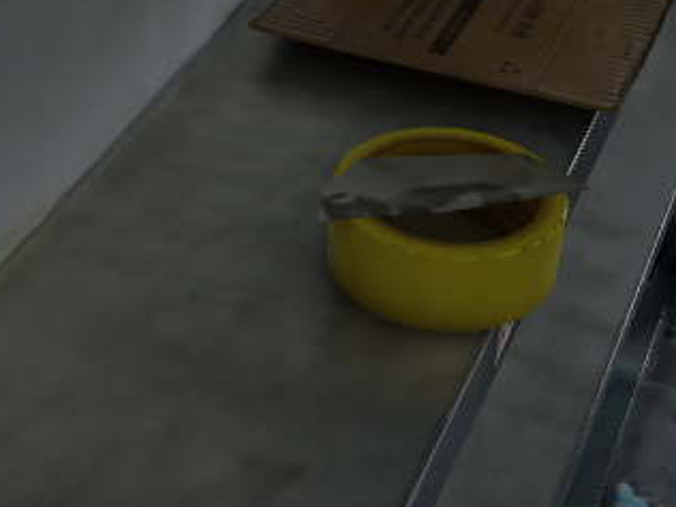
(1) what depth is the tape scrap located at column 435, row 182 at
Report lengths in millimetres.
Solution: 619
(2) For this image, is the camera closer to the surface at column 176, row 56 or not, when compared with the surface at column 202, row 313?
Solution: no
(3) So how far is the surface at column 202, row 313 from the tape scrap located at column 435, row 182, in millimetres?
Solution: 108
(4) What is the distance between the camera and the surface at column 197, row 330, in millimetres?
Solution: 595
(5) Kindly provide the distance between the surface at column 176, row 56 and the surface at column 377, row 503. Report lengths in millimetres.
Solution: 284
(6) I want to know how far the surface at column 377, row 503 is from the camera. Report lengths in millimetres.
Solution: 523
